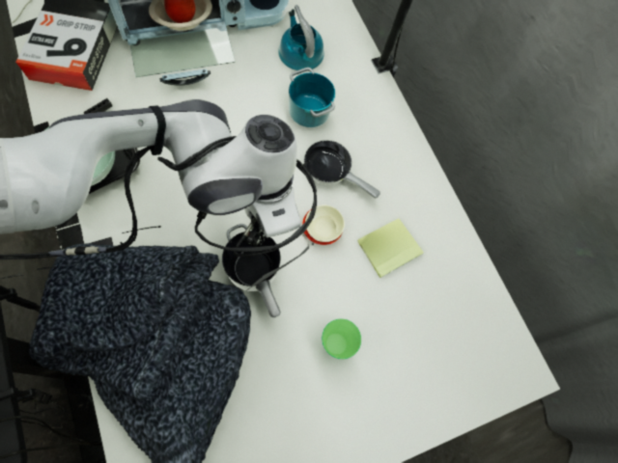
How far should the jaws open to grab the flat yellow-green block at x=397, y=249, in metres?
About 0.120 metres
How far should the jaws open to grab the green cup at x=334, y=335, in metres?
About 0.078 metres
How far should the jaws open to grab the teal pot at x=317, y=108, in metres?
About 0.116 metres
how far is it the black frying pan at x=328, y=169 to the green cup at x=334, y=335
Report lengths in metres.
About 0.399 metres
